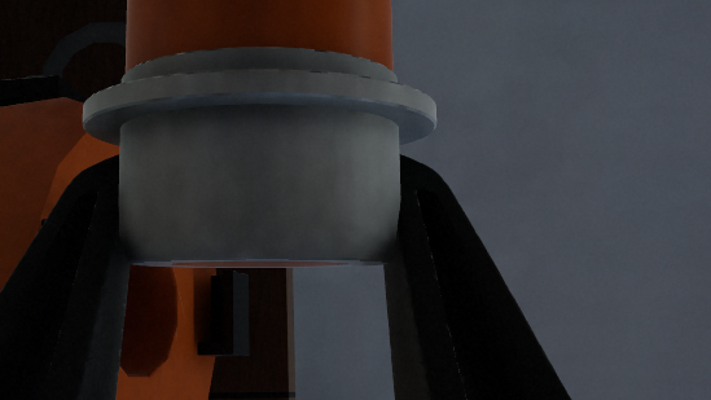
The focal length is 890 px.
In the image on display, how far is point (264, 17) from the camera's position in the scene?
0.345 feet

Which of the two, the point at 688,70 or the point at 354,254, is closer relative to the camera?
the point at 354,254

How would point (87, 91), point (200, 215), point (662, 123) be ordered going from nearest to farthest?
point (200, 215), point (87, 91), point (662, 123)

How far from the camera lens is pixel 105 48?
0.36 m

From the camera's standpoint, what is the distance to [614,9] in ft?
1.81

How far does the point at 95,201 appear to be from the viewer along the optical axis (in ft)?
0.39

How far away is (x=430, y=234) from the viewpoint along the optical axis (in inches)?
4.93

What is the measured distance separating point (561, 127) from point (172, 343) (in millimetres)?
344

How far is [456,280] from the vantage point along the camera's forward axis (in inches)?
4.56

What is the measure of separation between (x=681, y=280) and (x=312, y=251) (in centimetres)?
44.4

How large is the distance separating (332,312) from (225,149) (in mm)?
424

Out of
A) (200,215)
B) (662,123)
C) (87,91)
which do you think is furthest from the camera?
(662,123)

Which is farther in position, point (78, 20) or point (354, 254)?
point (78, 20)

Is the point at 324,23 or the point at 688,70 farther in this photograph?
the point at 688,70

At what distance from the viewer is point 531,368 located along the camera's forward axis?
0.10 meters

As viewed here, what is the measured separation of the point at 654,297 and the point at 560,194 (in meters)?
0.07

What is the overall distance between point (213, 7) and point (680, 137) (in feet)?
1.54

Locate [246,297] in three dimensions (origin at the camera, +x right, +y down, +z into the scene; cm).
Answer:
(-3.4, 3.0, 27.5)

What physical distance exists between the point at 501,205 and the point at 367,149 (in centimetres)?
42.6

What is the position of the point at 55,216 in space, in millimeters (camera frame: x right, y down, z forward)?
(-39, 2, 112)

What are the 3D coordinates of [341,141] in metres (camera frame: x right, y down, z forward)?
(-0.002, -0.007, 0.107)

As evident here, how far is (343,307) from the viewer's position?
0.52 metres

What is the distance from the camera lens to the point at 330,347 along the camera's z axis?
0.52 meters
